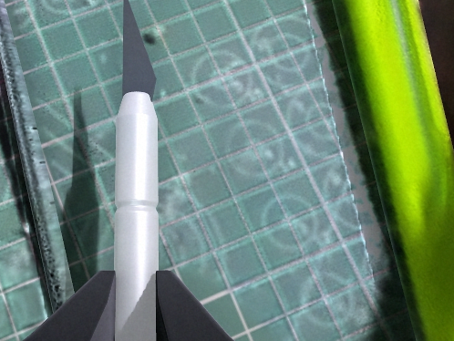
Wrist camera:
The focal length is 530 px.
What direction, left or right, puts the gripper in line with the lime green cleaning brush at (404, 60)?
right

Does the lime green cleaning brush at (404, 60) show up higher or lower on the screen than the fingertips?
higher

